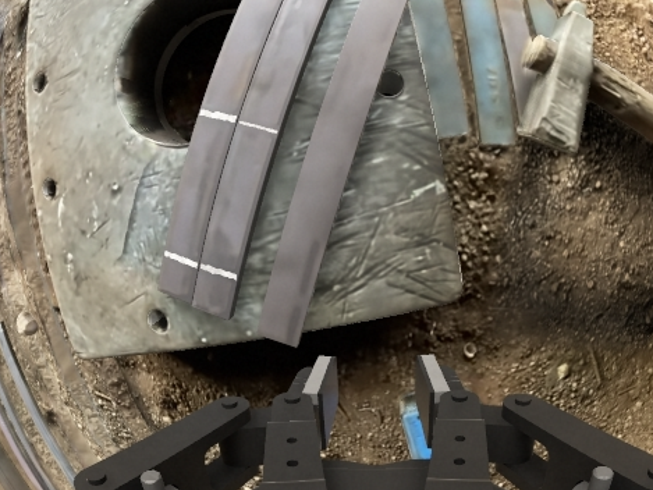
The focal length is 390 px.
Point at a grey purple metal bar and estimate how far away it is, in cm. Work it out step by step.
Pixel: (373, 29)
Opposite edges: (306, 151), (352, 165)
Span in the image = sqrt((352 - 306)**2 + (165 - 151)**2) = 48 px
Physical span ~ 2.5 cm
Depth = focal length * physical span / span in the image = 390 * 2.5 / 48 = 20.3 cm
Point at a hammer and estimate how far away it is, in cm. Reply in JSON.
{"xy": [553, 92], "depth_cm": 22.8}
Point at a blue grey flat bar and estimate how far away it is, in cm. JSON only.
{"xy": [486, 110], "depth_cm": 25.8}
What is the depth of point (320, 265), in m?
0.203
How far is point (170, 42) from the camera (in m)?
0.240
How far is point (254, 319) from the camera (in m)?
0.215
